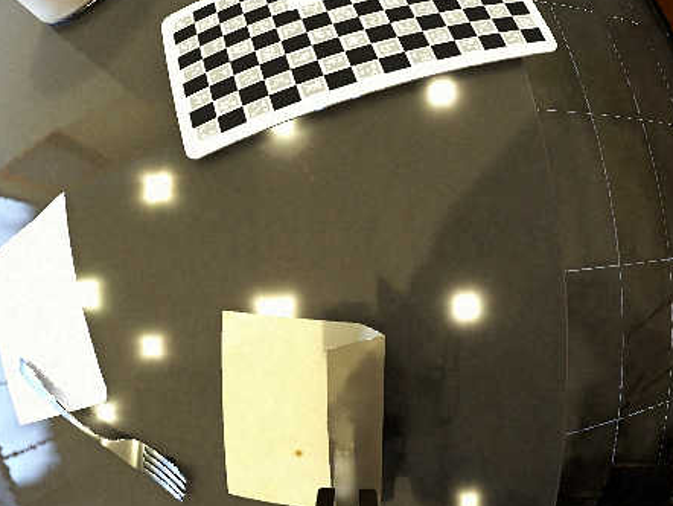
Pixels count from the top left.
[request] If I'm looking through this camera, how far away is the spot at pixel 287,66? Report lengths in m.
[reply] 0.206 m
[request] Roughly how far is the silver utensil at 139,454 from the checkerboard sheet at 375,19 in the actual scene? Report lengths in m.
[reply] 0.348 m
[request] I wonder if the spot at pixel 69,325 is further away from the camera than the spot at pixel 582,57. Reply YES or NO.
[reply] NO
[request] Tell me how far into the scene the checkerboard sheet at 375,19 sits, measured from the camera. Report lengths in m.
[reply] 0.202 m
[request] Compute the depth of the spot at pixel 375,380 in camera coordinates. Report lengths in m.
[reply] 0.150 m
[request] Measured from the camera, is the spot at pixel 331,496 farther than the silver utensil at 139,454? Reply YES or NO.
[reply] NO
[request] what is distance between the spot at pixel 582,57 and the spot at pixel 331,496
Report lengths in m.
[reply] 1.719 m
